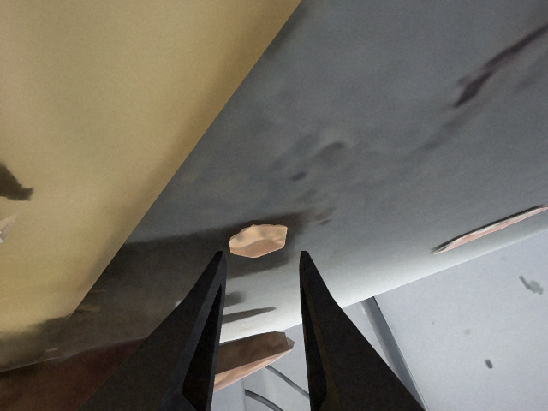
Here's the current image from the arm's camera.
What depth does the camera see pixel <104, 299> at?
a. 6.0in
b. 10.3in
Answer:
a
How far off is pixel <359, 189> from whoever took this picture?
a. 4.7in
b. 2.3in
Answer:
a
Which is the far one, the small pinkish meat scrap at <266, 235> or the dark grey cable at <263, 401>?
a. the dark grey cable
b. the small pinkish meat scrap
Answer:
a
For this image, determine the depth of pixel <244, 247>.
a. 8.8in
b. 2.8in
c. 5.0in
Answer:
c
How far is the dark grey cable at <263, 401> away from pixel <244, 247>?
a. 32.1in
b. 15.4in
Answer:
a
